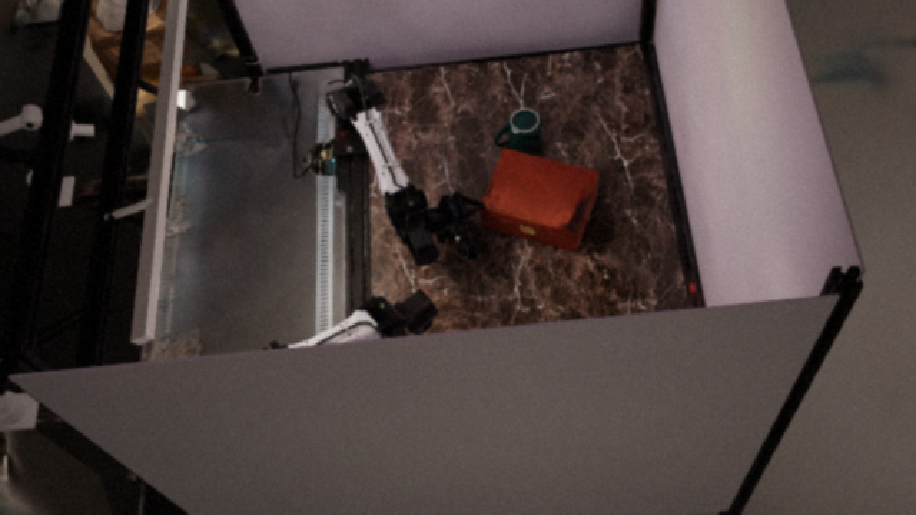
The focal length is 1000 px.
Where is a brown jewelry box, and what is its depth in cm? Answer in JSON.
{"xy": [515, 183], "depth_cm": 228.0}
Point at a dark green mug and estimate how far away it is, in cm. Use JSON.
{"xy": [524, 120], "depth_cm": 237.4}
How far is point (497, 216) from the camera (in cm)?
226.9
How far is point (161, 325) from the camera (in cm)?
229.4
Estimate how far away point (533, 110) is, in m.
2.38
